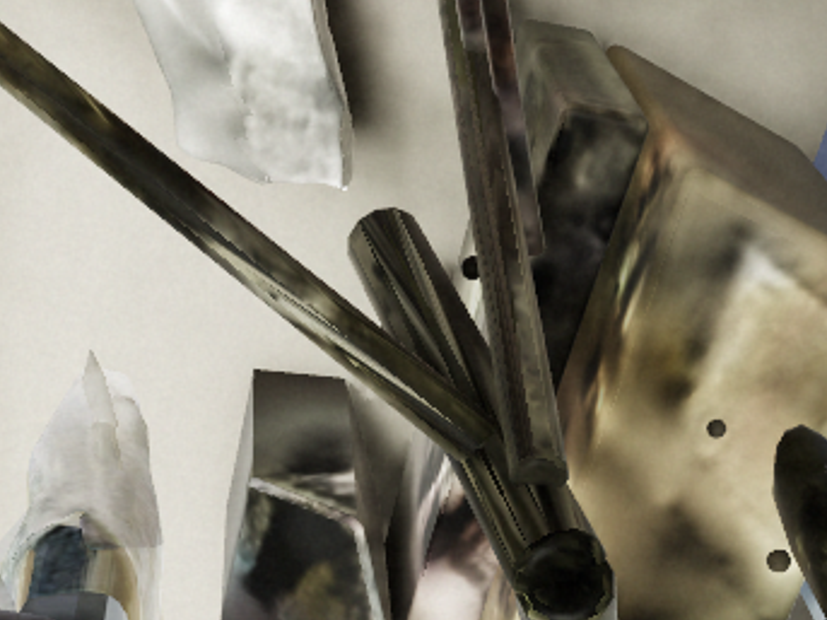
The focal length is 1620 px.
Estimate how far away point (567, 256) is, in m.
0.42
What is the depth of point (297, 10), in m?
0.39
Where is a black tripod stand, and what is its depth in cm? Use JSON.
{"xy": [430, 319], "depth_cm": 33.1}
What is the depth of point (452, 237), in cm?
50.0
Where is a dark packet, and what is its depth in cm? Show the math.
Pixel: (292, 531)
Edge pixels: (222, 596), (388, 575)
Span in pixels = sqrt((388 - 222)^2 + (596 - 575)^2) = 167 px
True span ≈ 5.0 cm
Distance = focal length * true span / span in pixels = 1620 * 5.0 / 167 = 48.5 cm
